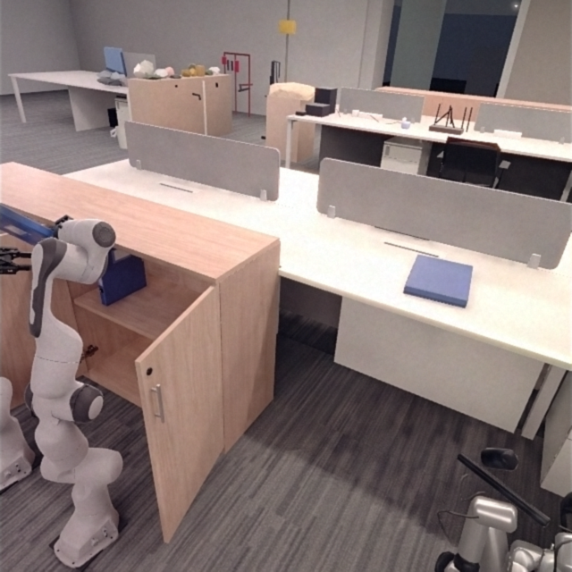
Q1. How far into the scene is the blue folder at (429, 284), counting from the camera (meters)? A rough figure will do.
A1. 1.7 m

Q2. I want the one farther from the camera, the point at (134, 132) or the point at (190, 247).
A2. the point at (134, 132)

Q3. How much farther off is the point at (467, 241) than the point at (78, 221) (meters)? A rough figure will do.
A3. 0.8 m

Q4. How far does the point at (416, 309) lie from the point of view of this shot (meters)? A rough figure will do.
A4. 1.6 m

Q5. distance the cabinet door at (185, 455) and the blue folder at (429, 284)
(Unit: meters) A rough figure will do.
A5. 1.1 m

Q6. Say whether the cabinet door at (185, 455) is located less than 0.78 m from the camera that shot this.
A6. nope

Q7. Please tell me the depth of the point at (81, 230) as seen from the camera. (Unit: meters) A rough figure will do.
A7. 1.2 m

